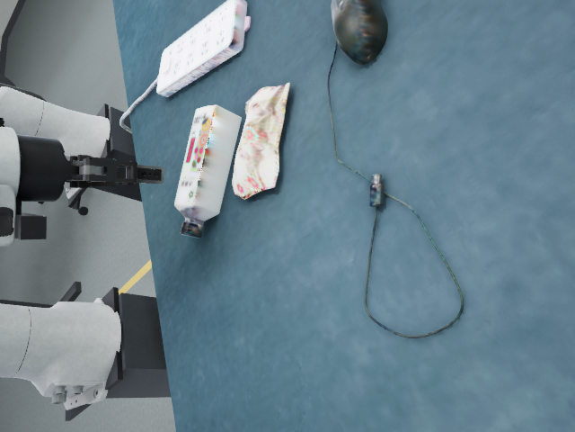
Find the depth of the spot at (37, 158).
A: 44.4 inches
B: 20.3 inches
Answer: B
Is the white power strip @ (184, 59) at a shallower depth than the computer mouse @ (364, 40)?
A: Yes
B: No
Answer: B
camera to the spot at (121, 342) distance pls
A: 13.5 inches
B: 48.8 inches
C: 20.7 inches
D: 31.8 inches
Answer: D
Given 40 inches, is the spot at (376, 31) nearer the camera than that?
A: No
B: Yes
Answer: B
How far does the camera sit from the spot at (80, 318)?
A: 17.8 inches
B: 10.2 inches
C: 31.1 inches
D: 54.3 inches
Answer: C
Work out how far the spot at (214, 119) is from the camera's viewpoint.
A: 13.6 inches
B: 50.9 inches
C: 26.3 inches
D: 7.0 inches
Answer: C
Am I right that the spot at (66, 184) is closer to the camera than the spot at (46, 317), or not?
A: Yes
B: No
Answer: B
